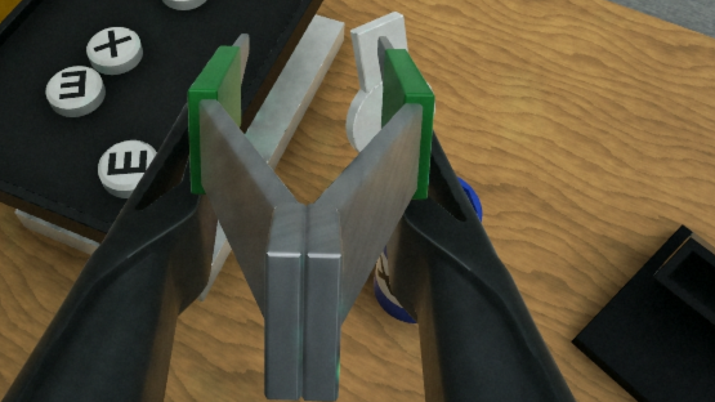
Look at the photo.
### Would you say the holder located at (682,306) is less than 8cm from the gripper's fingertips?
No.

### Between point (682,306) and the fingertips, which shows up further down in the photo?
Point (682,306).

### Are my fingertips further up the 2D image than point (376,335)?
Yes.

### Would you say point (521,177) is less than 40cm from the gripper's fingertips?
Yes.

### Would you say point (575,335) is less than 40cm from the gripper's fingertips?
Yes.

